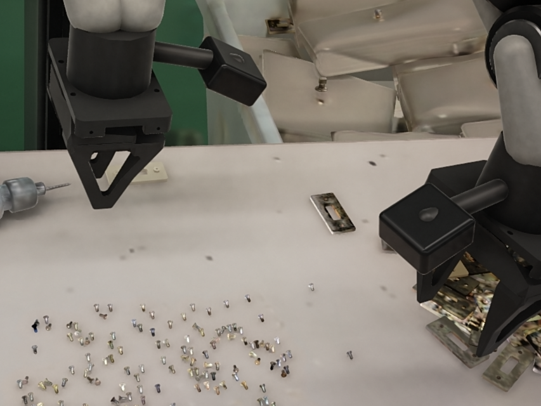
- Can you tell how much farther the camera is from the spot at (430,47) than from the spot at (148,96)? Tell me briefly.
- 960 mm.
- Give me the range from the camera to the spot at (92,110). Answer in a sentence.
- It's 724 mm away.
- 3000 mm: is the spot at (351,50) farther than that from the camera? (yes/no)
- No.
- Find which of the spot at (418,269) and the spot at (35,143) lies farther from the camera. Tell me briefly.
- Probably the spot at (35,143).
- please estimate depth for the spot at (243,75)
Tell me briefly.
- Roughly 771 mm.
- Q: distance between the spot at (418,269) and the spot at (92,110)? Tell me briefly.
- Close to 235 mm.
- What's the as-the-crow-flies distance from the spot at (148,96) to the spot at (351,50)? Tell me briefly.
- Approximately 958 mm.
